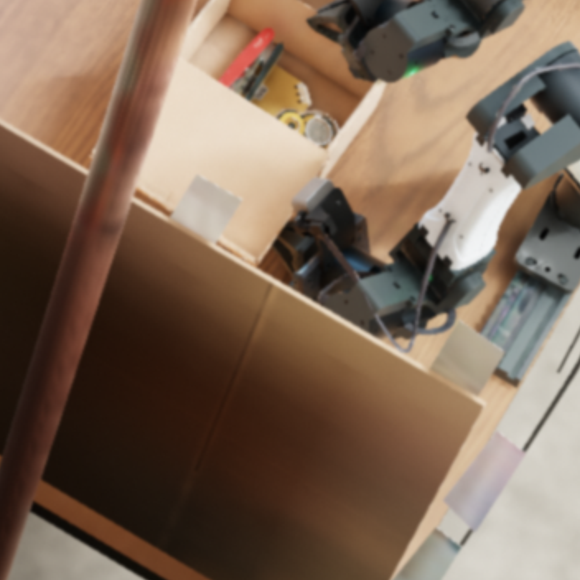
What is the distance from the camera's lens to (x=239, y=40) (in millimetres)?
4231

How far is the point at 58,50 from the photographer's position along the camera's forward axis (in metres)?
4.19

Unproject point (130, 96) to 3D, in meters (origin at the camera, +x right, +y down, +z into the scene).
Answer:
(-0.126, -0.154, 3.225)

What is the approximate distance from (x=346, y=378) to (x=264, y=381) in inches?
4.23

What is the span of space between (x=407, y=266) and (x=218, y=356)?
458 mm

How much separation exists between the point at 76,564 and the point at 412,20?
104.1cm

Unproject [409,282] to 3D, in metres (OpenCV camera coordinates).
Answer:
(0.117, -0.007, 3.980)

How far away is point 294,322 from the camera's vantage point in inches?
136.44

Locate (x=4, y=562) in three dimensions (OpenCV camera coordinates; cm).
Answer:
(-28.6, 27.2, 407.1)

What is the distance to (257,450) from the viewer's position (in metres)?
3.69

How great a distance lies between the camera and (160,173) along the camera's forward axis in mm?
4078

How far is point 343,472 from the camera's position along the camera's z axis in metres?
3.64

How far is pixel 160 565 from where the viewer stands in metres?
3.96

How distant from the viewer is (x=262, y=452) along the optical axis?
3687 millimetres

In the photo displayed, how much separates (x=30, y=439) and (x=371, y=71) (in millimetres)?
519

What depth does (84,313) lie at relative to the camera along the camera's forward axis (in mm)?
3570
